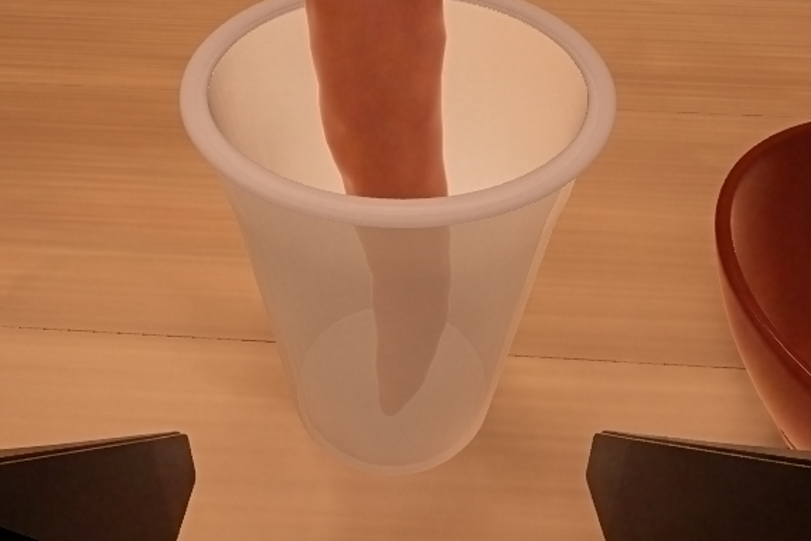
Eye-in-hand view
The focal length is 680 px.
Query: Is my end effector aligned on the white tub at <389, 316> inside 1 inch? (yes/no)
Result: Yes
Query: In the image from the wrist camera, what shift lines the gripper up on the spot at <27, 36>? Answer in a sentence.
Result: Getting the TCP in line with the spot at <27, 36> takes 8.2 inches left and 0.2 inches up.
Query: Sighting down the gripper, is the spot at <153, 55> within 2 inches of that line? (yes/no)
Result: No
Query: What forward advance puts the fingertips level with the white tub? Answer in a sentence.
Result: The gripper's remaining advance to be level with the white tub is 1.0 inches.
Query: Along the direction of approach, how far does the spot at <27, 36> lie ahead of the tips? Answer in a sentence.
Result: Along the tool axis, the spot at <27, 36> sits beyond the tool tip by 12.1 inches.
